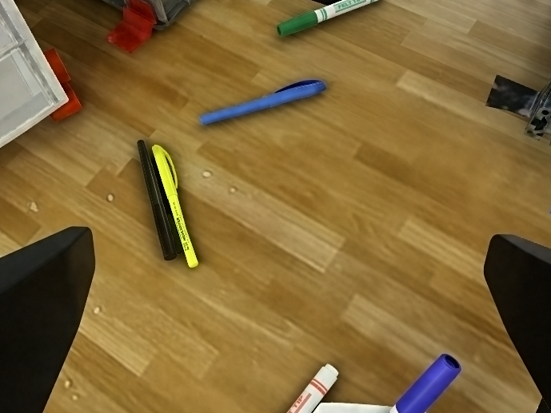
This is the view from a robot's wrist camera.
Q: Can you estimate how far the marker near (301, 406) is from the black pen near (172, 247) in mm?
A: 175 millimeters
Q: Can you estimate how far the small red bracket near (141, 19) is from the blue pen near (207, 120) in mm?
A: 168 millimeters
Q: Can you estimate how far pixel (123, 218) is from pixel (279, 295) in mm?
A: 167 millimeters
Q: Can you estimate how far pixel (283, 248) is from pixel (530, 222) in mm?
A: 230 millimeters
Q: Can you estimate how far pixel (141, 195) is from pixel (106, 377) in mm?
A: 172 millimeters
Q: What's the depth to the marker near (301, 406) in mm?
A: 395 millimeters
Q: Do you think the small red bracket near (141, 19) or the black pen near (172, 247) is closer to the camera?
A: the black pen
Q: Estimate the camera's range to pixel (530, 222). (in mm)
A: 481 millimeters
